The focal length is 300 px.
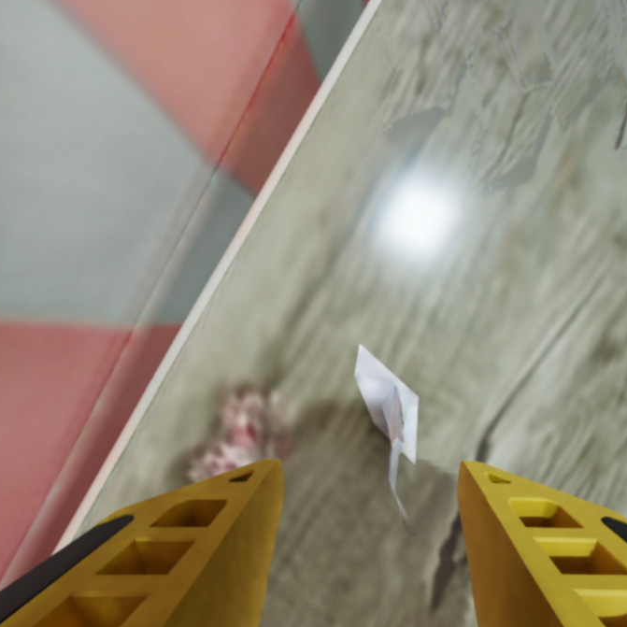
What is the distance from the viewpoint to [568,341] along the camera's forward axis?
113mm

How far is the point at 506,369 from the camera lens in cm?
12.0

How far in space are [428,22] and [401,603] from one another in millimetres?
266

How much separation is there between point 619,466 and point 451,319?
0.10m

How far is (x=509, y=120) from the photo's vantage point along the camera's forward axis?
0.403ft

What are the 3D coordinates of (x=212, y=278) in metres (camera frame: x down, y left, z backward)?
(-0.015, 0.041, -0.153)

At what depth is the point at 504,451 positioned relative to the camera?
119 millimetres

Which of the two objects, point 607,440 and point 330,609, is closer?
point 607,440

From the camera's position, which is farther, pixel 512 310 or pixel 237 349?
pixel 237 349

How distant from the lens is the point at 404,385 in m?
0.13

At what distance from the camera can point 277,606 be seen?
0.467ft

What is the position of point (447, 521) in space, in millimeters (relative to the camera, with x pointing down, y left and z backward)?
(95, -63, -124)

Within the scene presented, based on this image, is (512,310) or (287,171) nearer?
(512,310)

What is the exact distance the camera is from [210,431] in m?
0.15

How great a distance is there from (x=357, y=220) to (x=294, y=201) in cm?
3.0

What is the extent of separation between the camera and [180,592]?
4.6 cm

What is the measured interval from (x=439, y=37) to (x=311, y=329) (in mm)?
146
